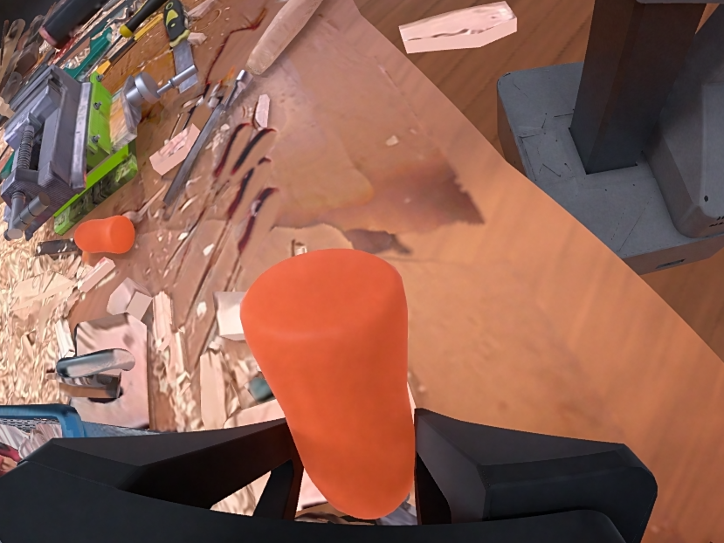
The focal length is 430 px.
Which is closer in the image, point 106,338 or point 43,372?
point 106,338

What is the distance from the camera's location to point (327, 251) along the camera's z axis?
93mm

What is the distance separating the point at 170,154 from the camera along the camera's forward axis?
35.3 centimetres

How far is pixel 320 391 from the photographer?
0.247ft

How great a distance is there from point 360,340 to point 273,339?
1.5cm

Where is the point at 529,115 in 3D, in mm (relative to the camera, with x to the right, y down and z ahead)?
(362, -340, 834)

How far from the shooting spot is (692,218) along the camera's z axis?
23.79 inches

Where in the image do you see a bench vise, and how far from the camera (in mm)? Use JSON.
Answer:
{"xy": [81, 127], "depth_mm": 327}

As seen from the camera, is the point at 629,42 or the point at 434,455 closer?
the point at 434,455

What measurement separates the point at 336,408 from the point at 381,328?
0.061ft

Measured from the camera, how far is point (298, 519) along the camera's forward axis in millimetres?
216

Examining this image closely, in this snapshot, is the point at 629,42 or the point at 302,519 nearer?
the point at 302,519

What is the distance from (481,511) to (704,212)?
799 mm

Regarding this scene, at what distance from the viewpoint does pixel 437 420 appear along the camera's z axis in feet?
0.26

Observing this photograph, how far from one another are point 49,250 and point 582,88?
0.85m

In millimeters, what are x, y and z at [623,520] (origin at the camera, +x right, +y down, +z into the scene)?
(28, 27, 34)

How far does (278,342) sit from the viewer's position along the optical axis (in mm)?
71

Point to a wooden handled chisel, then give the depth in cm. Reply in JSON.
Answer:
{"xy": [271, 47], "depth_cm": 35.3}

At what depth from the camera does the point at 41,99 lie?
0.29m
